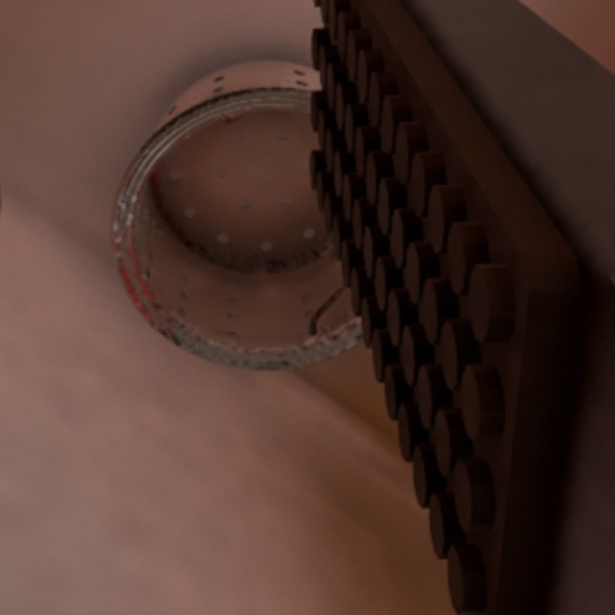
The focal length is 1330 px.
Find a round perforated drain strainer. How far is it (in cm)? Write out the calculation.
Location: (279, 295)
Edges: (201, 79), (250, 370)
Apparent span = √((250 − 201)² + (370 − 79)²) = 295 px
Actual span ≈ 7.7 cm
Distance from the camera = focal length × actual span / apparent span = 1330 × 7.7 / 295 = 34.7 cm
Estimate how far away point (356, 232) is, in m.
0.083
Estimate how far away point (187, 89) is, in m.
0.351
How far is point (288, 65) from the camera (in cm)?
34.4
